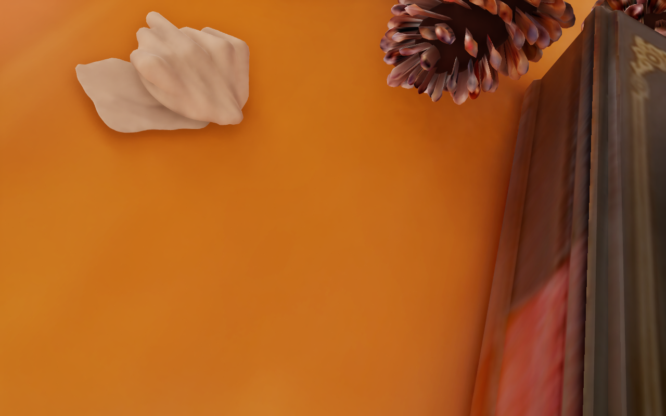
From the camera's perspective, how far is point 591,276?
6.89 inches

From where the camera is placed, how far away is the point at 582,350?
15.9cm

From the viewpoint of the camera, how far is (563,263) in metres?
0.199

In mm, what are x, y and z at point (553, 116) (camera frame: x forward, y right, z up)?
(278, 106, 44)

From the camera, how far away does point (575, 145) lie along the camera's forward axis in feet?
0.780

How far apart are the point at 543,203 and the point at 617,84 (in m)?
0.059

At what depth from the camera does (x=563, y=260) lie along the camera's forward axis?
20.0 cm

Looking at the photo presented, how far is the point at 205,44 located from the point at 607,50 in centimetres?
18.0

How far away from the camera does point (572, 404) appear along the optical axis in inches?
5.99

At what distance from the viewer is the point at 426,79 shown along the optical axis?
269 mm

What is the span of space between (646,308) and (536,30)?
0.142m

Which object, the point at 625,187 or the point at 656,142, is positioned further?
the point at 656,142

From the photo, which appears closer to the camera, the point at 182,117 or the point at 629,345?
the point at 629,345

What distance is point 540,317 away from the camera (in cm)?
19.5

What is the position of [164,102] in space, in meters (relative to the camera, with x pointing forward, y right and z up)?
(0.228, -0.066, 0.042)

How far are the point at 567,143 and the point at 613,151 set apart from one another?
34mm

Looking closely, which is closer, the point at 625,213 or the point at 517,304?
the point at 625,213
